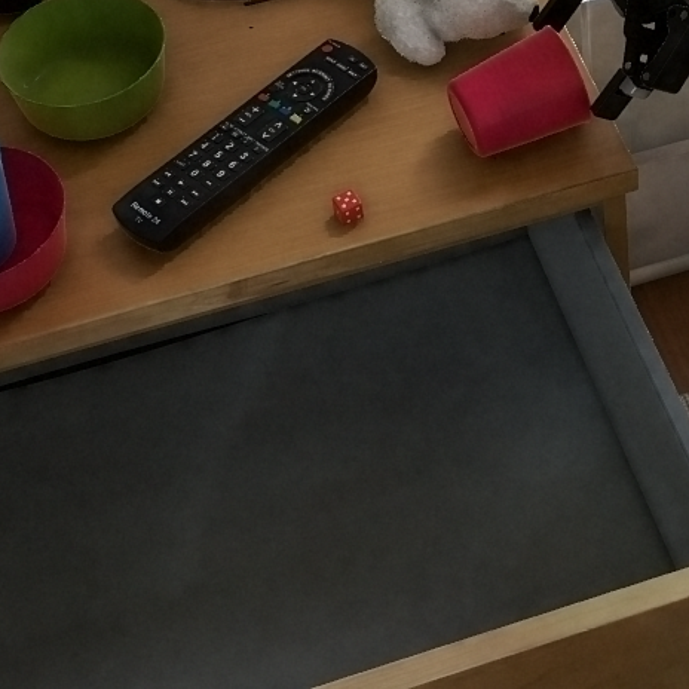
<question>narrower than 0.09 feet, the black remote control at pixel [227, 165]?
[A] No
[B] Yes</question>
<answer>A</answer>
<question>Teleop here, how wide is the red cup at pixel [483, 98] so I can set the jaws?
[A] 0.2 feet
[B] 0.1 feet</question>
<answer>A</answer>
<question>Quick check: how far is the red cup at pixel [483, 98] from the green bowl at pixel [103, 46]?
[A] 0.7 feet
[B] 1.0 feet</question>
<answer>B</answer>
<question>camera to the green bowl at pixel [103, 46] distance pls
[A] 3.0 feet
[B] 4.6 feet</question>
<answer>B</answer>
